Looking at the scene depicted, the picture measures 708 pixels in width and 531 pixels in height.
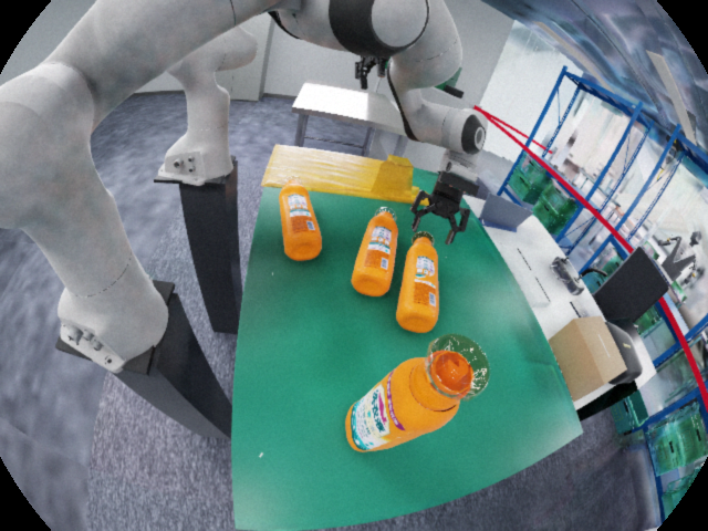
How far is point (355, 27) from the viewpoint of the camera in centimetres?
17.1

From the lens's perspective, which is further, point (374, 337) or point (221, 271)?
point (221, 271)

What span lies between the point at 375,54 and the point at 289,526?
58.7 cm

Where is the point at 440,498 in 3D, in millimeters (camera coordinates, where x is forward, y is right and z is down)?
(336, 147, 394)

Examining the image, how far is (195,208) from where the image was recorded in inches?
27.35

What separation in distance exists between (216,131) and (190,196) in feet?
0.663

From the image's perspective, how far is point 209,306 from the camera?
1038 millimetres

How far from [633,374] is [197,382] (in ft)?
4.374

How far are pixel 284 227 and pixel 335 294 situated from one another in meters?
0.192

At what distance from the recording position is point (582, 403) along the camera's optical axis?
1.760 ft

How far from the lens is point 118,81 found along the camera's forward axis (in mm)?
150

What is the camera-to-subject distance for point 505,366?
0.559 metres

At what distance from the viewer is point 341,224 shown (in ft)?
2.509

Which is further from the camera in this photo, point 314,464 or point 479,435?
point 479,435

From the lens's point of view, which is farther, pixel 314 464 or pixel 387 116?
pixel 387 116

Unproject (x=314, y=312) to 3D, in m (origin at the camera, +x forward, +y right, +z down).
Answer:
(0.547, -0.079, 0.094)

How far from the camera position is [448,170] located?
1.848ft
